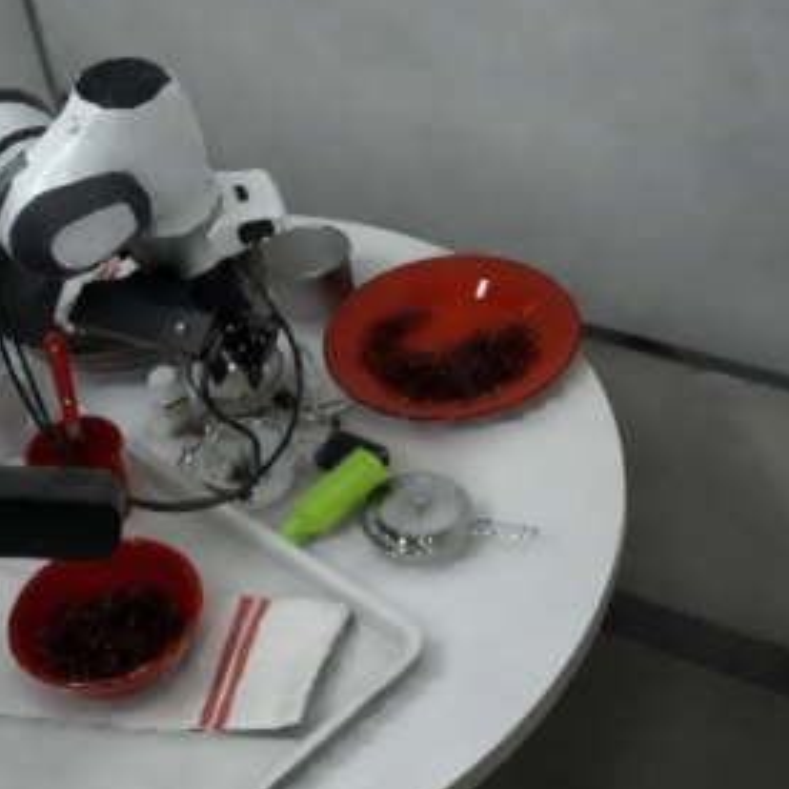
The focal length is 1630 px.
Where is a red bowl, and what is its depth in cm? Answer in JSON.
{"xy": [32, 601], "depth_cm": 137.9}
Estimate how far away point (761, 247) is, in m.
1.705
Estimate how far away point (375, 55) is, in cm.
181.2
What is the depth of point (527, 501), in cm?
147.7
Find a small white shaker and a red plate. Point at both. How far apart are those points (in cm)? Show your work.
Small white shaker: pixel (170, 384), depth ≈ 155.9 cm
Red plate: pixel (453, 298), depth ≈ 171.2 cm
Gap across the image ≈ 29.1 cm
Depth gap = 171.2 − 155.9 = 15.3 cm
Straight-line distance = √(gap across the image² + depth gap²) = √(29.1² + 15.3²) = 32.9 cm
